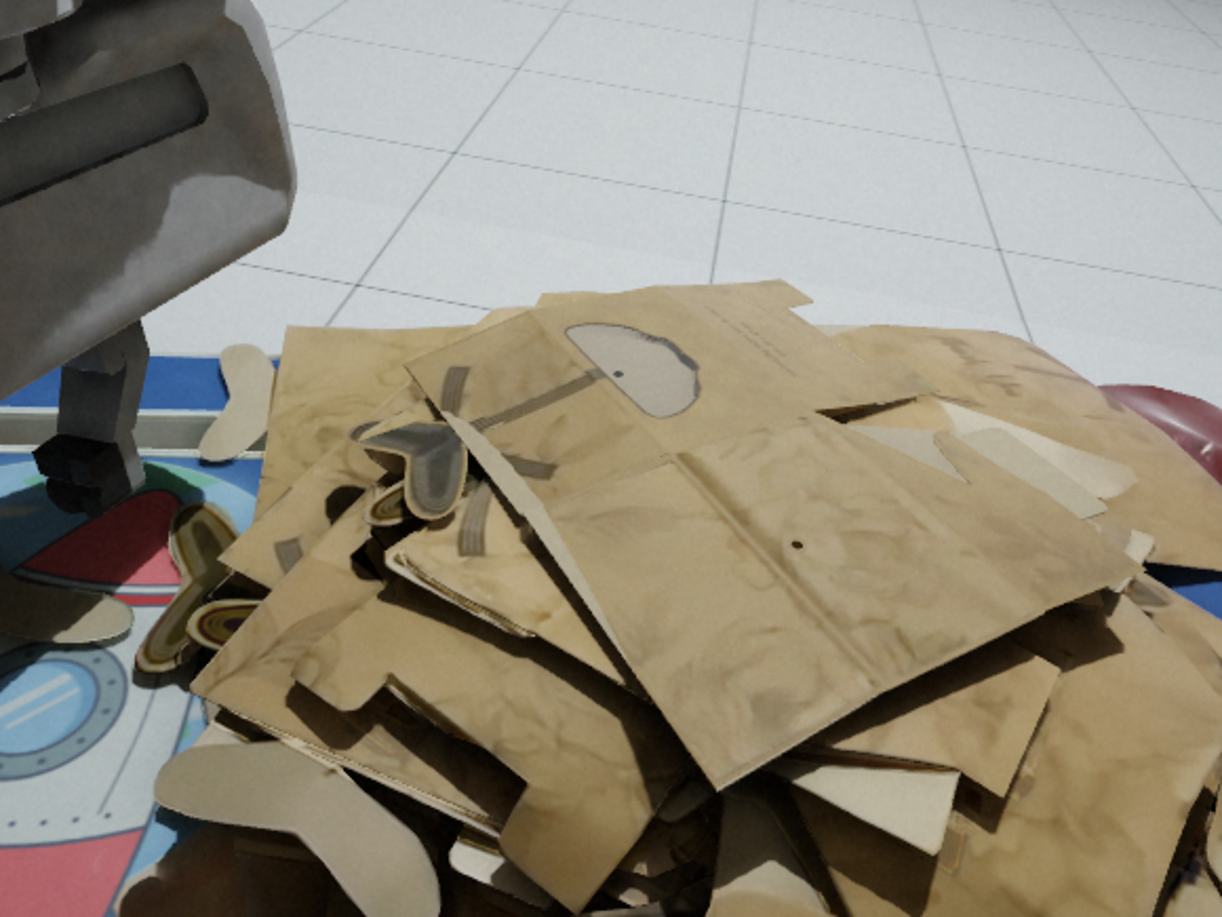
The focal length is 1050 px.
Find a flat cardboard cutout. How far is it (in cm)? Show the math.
Location: (258, 776)
Edge pixels: (188, 748), (440, 891)
Apparent size = sqrt((440 - 188)^2 + (891 - 748)^2) = 290 px
Actual size: about 5.9 cm
Depth = focal length * actual size / apparent size = 1050 * 5.9 / 290 = 21.4 cm
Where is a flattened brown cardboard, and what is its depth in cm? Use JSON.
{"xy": [852, 597], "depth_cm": 22.7}
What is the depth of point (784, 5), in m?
1.888
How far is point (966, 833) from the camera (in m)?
0.200
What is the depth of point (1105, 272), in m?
1.127
